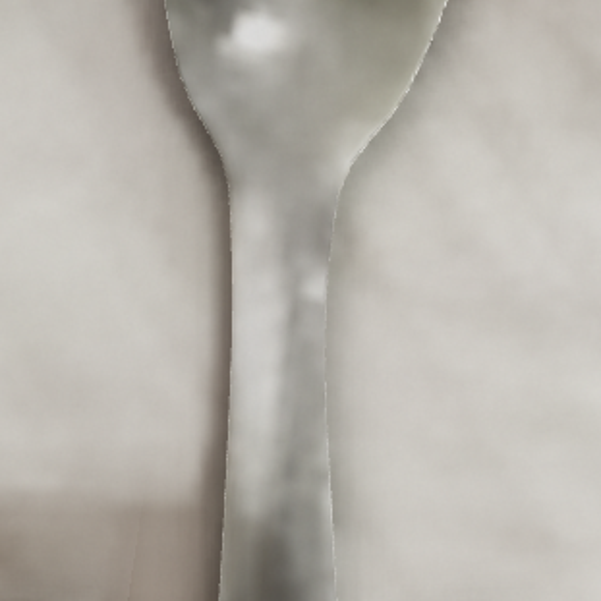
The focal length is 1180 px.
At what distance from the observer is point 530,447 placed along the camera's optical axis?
117mm

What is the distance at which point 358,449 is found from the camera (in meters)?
0.119

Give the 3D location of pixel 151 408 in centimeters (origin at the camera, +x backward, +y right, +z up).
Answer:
(-12.1, -1.5, -1.1)

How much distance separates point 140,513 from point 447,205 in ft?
0.147

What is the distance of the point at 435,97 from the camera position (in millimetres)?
127

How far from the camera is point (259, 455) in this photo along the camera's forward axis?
11.4cm

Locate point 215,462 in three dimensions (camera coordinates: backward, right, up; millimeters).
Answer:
(-119, -9, -16)

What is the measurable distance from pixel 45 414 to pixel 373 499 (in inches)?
1.36

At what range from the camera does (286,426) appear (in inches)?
4.53

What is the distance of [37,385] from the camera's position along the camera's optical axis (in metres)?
0.123

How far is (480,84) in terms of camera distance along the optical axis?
127 millimetres

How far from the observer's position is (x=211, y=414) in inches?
4.75

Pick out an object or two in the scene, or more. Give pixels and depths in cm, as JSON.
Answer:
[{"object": "spoon", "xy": [261, 12], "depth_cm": 12.7}]
